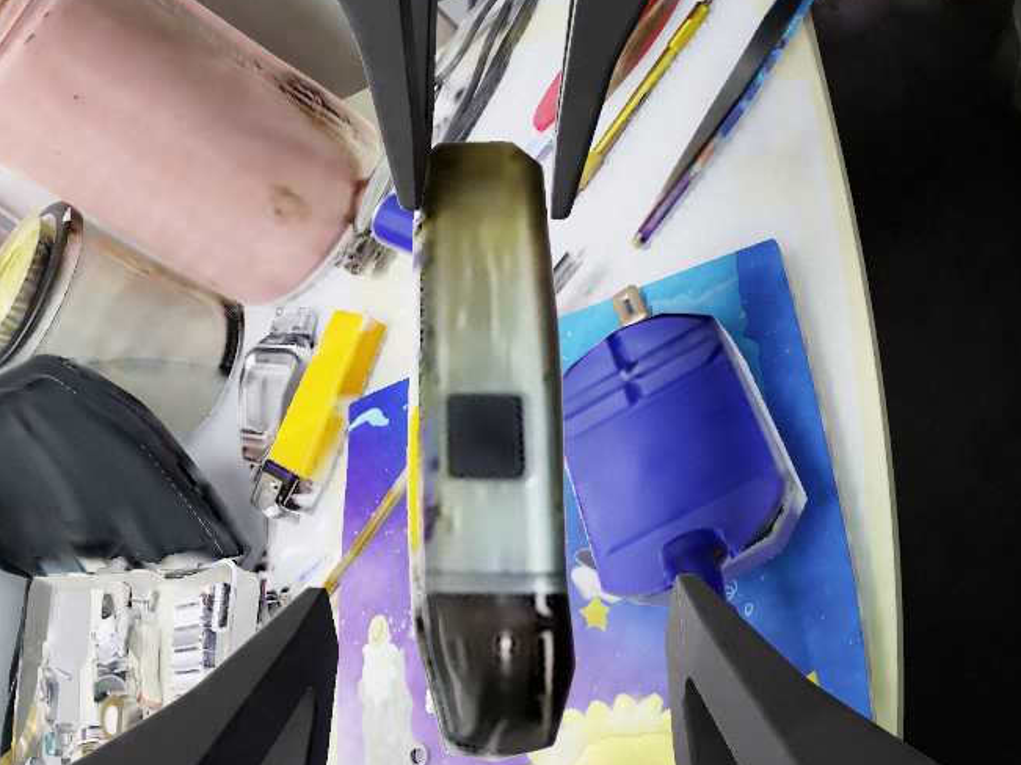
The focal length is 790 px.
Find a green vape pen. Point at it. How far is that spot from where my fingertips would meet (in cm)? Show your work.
Where the fingertips would meet: pixel (499, 614), depth ≈ 11.0 cm
Green vape pen: pixel (475, 304), depth ≈ 13.8 cm
Forward = object depth − fingertip depth = 13.8 − 11.0 = 2.8 cm
Right of the fingertips ≈ -0.5 cm
Down from the fingertips ≈ -4.6 cm
Straight-line distance = √(forward² + right² + down²) = √(2.8² + (-0.5)² + (-4.6)²) = 5.4 cm
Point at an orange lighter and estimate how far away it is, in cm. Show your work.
Location: (273, 491)
Opposite edges: (273, 519), (366, 315)
Size in pixels = √((366 − 273)² + (519 − 315)²) = 224 px
True size ≈ 8.0 cm
Distance from the camera = focal length × true size / size in pixels = 790 × 8.0 / 224 = 28.2 cm
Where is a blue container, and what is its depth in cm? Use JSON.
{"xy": [653, 472], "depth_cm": 17.8}
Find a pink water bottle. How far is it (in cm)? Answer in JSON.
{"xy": [254, 176], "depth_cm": 27.6}
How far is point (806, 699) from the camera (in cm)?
6.9
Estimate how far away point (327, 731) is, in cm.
10.2
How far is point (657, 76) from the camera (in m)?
0.256
